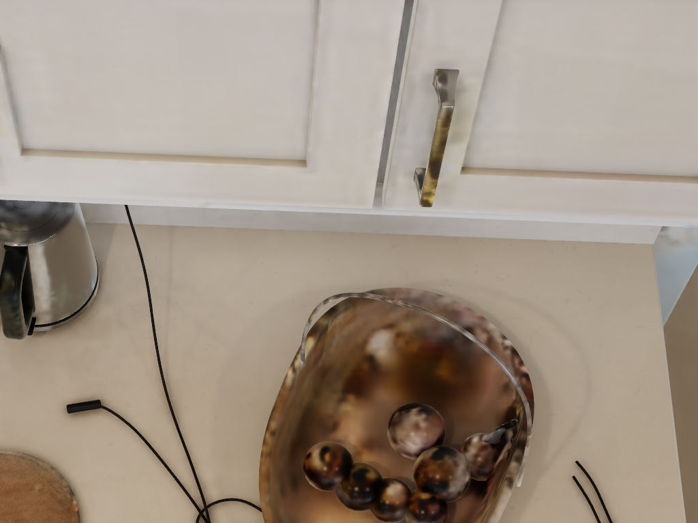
camera-nearest of the spot at pixel 336,403 and the spot at pixel 607,62: the spot at pixel 607,62
the spot at pixel 135,511 depth from viewpoint: 168 cm
range to the spot at pixel 484,247: 189 cm
the spot at pixel 579,366 observed depth: 181 cm
viewer distance to the spot at pixel 157,373: 177 cm
